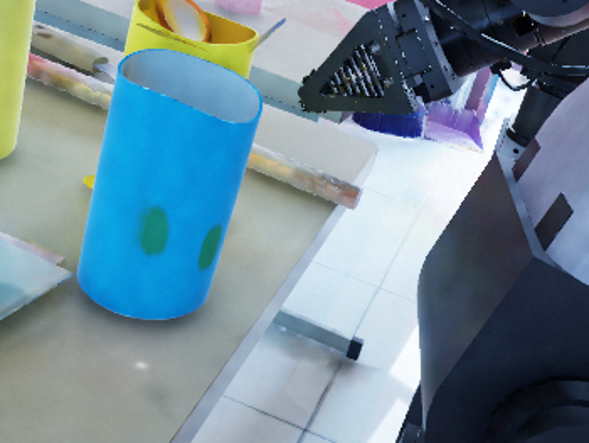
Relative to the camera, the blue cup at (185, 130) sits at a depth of 34 cm.
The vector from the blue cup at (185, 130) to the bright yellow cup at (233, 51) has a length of 8 cm.
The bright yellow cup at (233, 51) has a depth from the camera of 41 cm.
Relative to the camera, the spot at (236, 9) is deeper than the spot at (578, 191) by 90 cm.
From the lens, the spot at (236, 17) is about 104 cm away.
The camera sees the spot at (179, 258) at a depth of 37 cm.
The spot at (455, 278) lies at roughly 20 cm from the camera.
